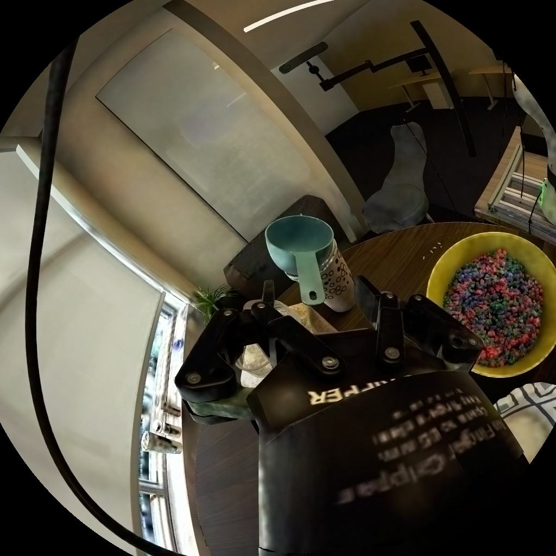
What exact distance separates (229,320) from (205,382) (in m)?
0.043

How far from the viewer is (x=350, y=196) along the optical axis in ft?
5.934

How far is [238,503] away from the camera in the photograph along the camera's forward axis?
0.693ft

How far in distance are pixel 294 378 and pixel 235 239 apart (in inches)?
68.01

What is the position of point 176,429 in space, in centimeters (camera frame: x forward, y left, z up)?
(67.2, 41.9, -62.6)

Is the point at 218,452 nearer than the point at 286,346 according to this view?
No

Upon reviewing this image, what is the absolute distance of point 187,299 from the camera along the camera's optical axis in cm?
152.5

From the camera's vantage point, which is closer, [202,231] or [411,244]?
[411,244]

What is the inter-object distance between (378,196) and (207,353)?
1721 millimetres

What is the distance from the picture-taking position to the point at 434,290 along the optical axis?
20.8 cm

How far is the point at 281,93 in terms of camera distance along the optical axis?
1233mm

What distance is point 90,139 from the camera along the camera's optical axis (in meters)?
0.962

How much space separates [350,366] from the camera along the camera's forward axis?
74 mm

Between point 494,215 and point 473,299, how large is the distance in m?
0.554

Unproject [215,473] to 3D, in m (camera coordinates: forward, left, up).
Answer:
(0.276, 0.118, -0.369)

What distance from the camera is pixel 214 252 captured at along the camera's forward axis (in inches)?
67.86
